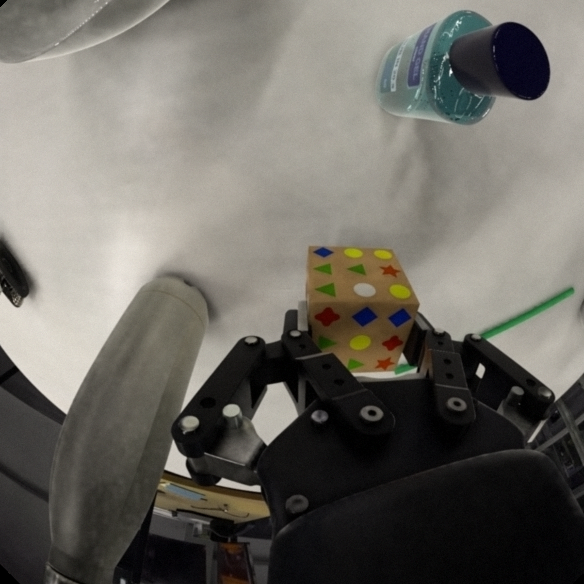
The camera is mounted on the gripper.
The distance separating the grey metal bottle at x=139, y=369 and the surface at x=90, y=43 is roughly 180 mm.
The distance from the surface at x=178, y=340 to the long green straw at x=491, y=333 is 302 mm.
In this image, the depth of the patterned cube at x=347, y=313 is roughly 127 mm.
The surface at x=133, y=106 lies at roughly 140 mm from the camera.
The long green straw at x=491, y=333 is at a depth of 249 mm.
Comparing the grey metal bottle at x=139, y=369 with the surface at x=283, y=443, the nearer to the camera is the surface at x=283, y=443.
